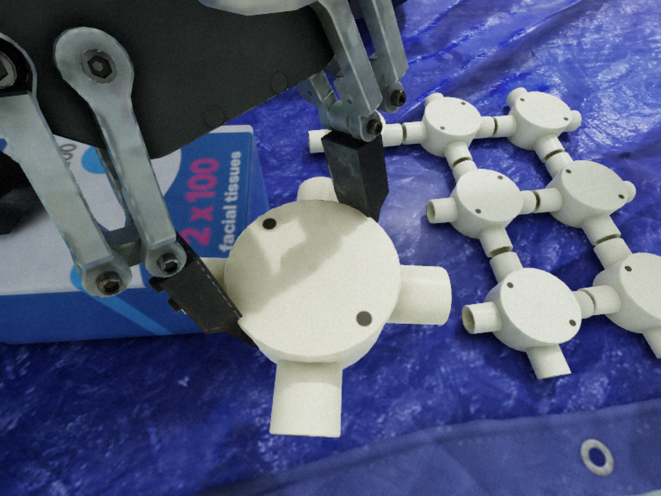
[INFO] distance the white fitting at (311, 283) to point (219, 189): 141 mm
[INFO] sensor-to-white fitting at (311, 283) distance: 121 mm
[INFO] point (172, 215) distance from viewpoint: 219 mm
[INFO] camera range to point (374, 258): 126 mm
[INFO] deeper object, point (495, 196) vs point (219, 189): point (495, 196)
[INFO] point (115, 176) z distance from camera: 85 mm
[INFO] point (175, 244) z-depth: 85 mm
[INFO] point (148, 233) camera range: 73 mm
